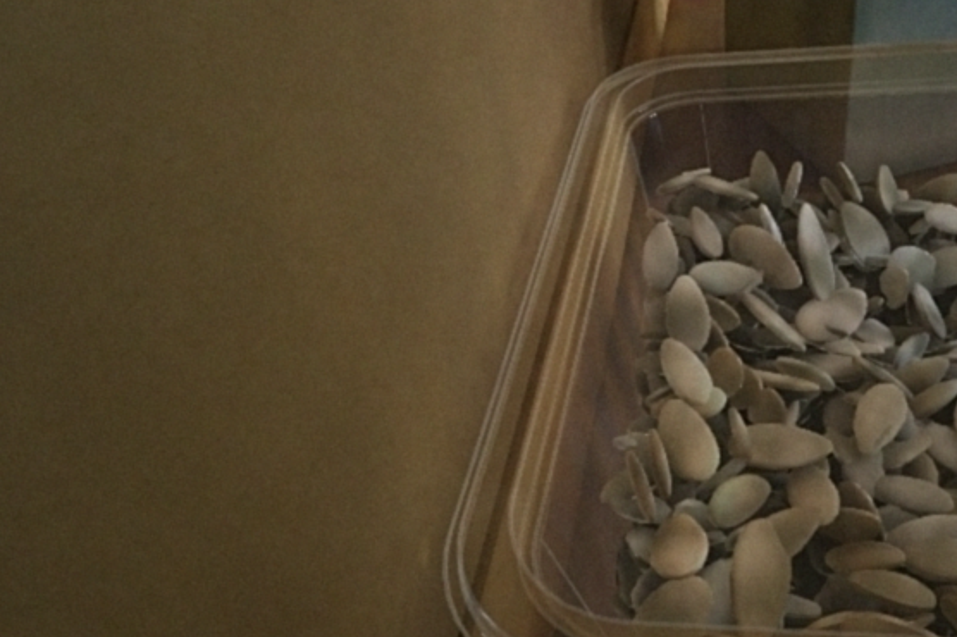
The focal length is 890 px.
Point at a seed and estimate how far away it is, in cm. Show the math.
Location: (932, 503)
Opposite edges: (874, 488), (953, 504)
Size in the image = sqrt((953 - 874)^2 + (504 - 488)^2) = 81 px
Actual size: about 1.5 cm
Distance from the camera = focal length * actual size / size in the image = 890 * 1.5 / 81 = 16.5 cm
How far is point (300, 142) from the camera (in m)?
0.097
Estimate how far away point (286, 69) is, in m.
0.095
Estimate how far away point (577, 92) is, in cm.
24.6
